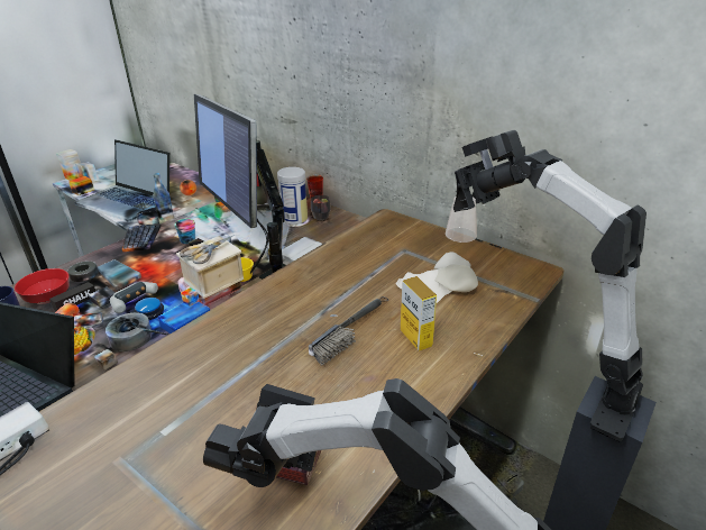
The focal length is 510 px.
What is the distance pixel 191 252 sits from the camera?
159.3 cm

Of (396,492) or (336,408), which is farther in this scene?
(396,492)

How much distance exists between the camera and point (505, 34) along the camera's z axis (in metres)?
1.446

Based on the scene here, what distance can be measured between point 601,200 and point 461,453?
23.22 inches

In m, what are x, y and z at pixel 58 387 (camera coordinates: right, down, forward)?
(-0.739, 0.308, 1.327)

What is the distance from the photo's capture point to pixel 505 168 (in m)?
1.142

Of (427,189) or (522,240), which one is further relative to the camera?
(427,189)

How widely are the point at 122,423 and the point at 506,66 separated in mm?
1387

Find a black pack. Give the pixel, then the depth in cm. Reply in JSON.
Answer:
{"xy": [70, 294], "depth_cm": 163.4}

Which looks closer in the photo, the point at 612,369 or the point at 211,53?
the point at 612,369

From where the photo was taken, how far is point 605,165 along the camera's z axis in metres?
1.423

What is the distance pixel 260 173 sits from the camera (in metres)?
1.922

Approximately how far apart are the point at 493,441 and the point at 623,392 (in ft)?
3.611

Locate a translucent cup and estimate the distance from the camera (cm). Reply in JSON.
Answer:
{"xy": [465, 231], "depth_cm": 131.7}

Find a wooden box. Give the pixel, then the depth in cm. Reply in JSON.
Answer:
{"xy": [219, 271], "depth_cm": 158.2}

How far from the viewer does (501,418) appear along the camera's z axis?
2.131m

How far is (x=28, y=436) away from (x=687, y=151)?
1677 mm

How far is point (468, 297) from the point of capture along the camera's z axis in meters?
1.523

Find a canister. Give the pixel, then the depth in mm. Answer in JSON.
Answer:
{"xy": [289, 186], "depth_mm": 2000}

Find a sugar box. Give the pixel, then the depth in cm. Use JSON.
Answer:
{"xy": [423, 308], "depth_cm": 125.6}

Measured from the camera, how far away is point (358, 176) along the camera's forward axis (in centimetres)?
206.9

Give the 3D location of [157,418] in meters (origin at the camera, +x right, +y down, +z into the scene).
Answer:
(-0.433, 0.340, 1.165)

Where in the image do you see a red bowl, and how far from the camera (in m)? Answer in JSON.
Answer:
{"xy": [31, 291], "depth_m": 1.697}
